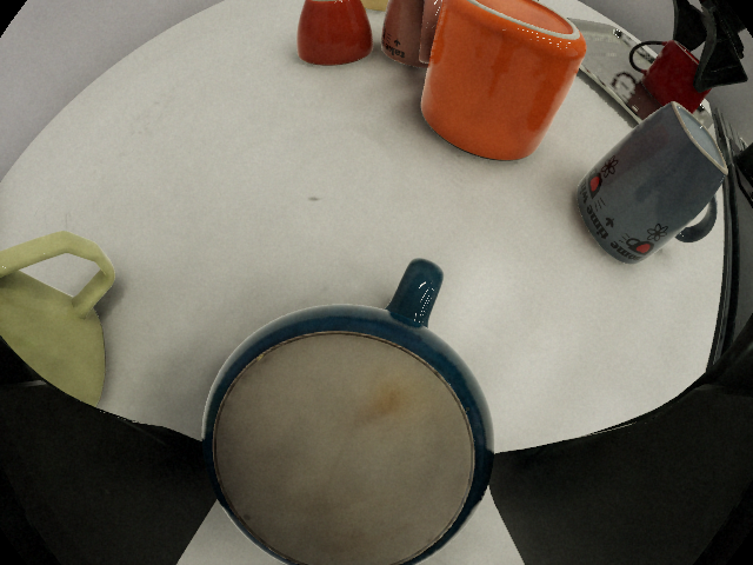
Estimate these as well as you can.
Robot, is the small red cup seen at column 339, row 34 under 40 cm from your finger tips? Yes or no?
yes

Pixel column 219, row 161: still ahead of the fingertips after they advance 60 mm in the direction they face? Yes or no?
yes

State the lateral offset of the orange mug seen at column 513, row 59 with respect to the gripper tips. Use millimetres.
Around 69 mm right.

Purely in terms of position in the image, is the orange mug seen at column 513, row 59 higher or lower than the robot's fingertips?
The orange mug seen at column 513, row 59 is higher in the image.

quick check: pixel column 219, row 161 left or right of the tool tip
Going by the photo, left.

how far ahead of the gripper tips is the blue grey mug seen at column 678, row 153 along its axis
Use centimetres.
About 1.8 cm along the axis.

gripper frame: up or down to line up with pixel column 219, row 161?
Shift up.

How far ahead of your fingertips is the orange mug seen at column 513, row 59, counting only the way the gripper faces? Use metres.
0.045 m forward.

